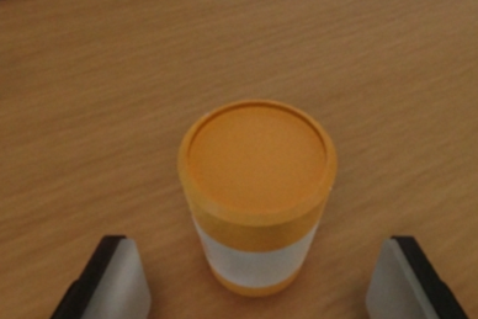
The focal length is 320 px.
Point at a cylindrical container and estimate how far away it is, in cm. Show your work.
Location: (251, 202)
Edges: (193, 217), (336, 170)
Size in pixels = √((336 − 193)² + (217 − 170)²) = 151 px
True size ≈ 3.9 cm
Depth = focal length × true size / size in pixels = 320 × 3.9 / 151 = 8.3 cm
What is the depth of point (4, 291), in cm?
13.1
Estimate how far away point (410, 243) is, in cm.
8.5
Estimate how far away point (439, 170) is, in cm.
16.5
